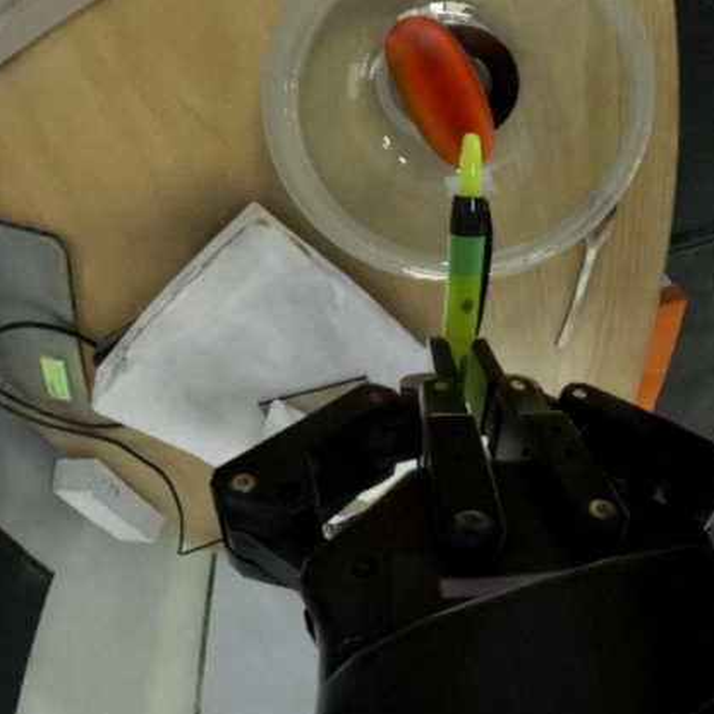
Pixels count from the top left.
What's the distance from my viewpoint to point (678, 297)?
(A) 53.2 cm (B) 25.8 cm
A
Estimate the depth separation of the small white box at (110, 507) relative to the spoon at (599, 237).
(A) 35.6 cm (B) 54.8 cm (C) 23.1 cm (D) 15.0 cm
C
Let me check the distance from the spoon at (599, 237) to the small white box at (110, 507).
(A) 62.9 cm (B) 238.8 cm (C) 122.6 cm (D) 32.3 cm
A
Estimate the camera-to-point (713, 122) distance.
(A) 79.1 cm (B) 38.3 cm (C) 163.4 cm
A
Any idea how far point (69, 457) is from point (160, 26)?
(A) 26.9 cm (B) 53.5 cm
B
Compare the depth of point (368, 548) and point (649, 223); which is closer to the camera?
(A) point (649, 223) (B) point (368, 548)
B
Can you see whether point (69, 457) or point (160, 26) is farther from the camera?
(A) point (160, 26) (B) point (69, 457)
B
